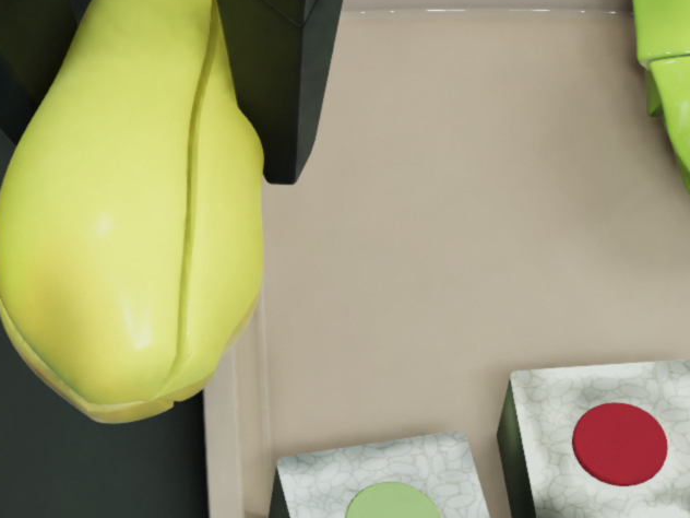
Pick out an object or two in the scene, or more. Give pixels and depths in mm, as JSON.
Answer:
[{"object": "yellow toy", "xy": [175, 221], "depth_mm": 489}]

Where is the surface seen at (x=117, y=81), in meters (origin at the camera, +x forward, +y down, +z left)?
(0.506, -0.023, 0.029)

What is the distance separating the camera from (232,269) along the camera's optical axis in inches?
19.41

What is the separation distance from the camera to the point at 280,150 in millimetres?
519

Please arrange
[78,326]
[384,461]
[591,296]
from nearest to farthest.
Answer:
[78,326], [384,461], [591,296]

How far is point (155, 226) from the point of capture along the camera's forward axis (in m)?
0.488

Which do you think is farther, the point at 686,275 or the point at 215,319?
the point at 686,275

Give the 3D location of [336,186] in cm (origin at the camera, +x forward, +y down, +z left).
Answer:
(82.0, -1.5, 0.2)

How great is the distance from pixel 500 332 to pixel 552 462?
49mm

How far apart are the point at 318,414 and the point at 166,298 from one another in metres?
0.303

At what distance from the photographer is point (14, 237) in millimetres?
494

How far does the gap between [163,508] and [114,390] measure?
0.950 ft

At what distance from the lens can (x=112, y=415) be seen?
494 mm

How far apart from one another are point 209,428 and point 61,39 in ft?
0.817

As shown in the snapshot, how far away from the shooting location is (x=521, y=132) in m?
0.832

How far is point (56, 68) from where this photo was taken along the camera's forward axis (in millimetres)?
528

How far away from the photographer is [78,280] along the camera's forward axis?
0.486m

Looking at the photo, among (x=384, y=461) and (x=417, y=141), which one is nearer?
(x=384, y=461)
